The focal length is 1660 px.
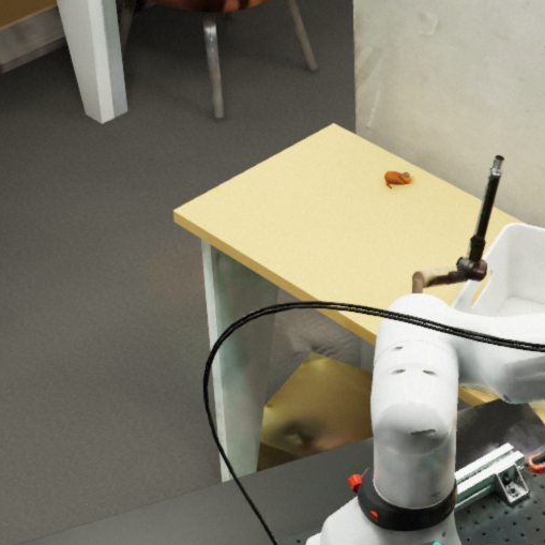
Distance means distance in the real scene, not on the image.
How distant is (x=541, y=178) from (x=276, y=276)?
539 mm

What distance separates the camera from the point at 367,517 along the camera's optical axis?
2.248 metres

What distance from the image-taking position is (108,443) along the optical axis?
3.875 metres

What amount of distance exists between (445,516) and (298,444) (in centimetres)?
148.5

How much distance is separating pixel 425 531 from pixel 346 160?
132.5 cm

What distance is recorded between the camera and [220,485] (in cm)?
256.9

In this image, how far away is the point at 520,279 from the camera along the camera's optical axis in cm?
300.2

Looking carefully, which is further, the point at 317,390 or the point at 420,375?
the point at 317,390

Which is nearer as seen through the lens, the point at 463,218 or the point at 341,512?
the point at 341,512

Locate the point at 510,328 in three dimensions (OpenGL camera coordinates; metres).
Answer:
(0.299, -0.070, -2.077)

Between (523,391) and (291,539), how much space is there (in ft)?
1.769

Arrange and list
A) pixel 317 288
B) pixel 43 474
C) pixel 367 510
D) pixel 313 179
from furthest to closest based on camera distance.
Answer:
pixel 43 474
pixel 313 179
pixel 317 288
pixel 367 510

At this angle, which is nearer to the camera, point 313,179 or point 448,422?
point 448,422

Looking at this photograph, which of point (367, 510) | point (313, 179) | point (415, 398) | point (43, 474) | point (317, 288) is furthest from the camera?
point (43, 474)

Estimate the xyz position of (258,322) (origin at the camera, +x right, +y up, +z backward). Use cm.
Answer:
(-2.9, -10.7, -351.9)

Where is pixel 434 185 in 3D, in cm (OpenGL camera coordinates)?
(32.6, 17.5, -333.9)

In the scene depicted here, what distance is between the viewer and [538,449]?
259.3cm

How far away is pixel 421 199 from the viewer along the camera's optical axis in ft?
10.831

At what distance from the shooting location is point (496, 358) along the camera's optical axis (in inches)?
81.32

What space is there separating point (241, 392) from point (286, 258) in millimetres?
516

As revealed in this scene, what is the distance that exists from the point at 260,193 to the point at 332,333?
895 mm

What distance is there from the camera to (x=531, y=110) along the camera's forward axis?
121.65 inches

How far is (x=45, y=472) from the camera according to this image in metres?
3.806
